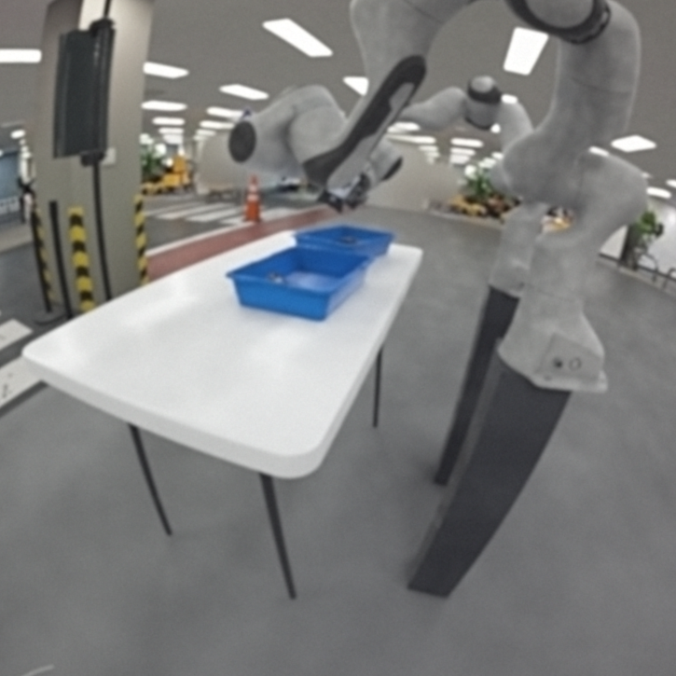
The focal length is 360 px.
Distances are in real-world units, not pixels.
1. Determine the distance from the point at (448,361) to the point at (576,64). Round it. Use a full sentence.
The actual distance between the point at (448,361) and the point at (576,64) is close to 2.11 m.
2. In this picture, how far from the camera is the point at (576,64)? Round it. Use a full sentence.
Measured from the camera, the point at (576,64) is 0.27 m away.
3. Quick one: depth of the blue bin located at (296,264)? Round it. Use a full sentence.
The z-distance from the camera to the blue bin located at (296,264) is 0.96 m.
